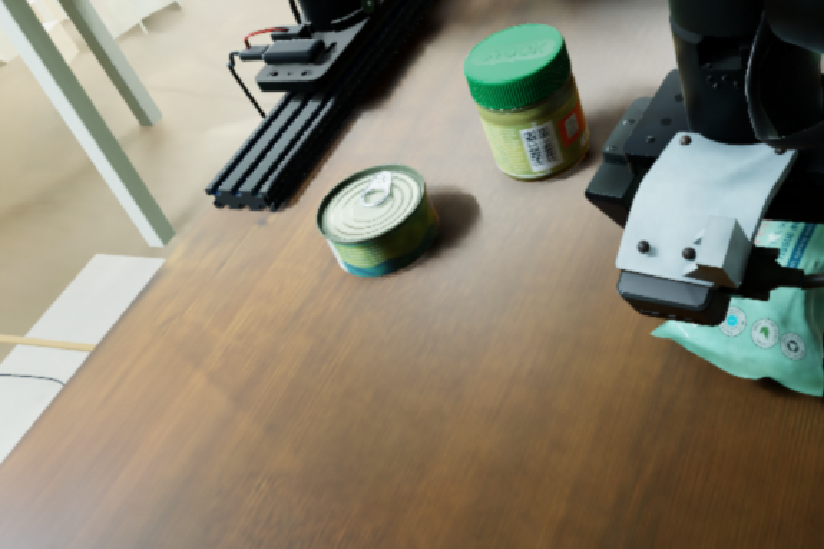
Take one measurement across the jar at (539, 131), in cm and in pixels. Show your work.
Real span ~ 6.4 cm
Opposite edges: (491, 148), (584, 116)
Apparent span = sqrt((584 - 491)**2 + (148 - 116)**2) = 98 px
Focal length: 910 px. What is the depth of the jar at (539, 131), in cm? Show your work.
Depth = focal length * real span / apparent span = 910 * 6.4 / 98 = 59.4 cm
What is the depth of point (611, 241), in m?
0.55
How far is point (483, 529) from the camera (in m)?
0.43
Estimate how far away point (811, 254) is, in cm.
45.2
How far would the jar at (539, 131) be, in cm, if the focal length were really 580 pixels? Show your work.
Depth = focal length * real span / apparent span = 580 * 6.4 / 98 = 37.9 cm
